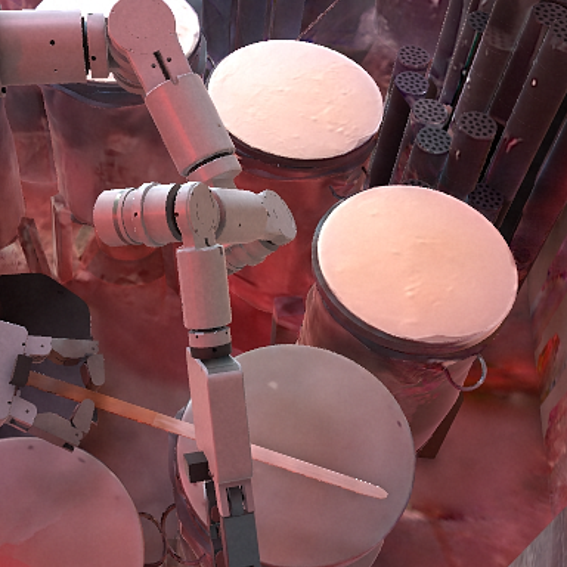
**Question:** Compare the long wooden stick @ [127, 412] with the pale disc @ [247, 89]: which one is closer to the camera?
**Answer:** the long wooden stick

**Question:** Work out which of the dark perforated cylinders @ [467, 46] and the spot at [247, 529] is closer to the camera.
**Answer:** the spot at [247, 529]

**Question:** distance from the spot at [6, 371] to the spot at [247, 529] (meters)?
**Answer:** 0.52m

**Question:** farther from camera: the spot at [145, 263] than the spot at [217, 328]? Return a boolean.
**Answer:** true

**Question:** How far does the spot at [529, 42] lie from the point of view of this shot (meters)?
**Answer:** 1.84m

**Question:** the depth at the spot at [374, 220] (meters)?
**Answer:** 1.69m

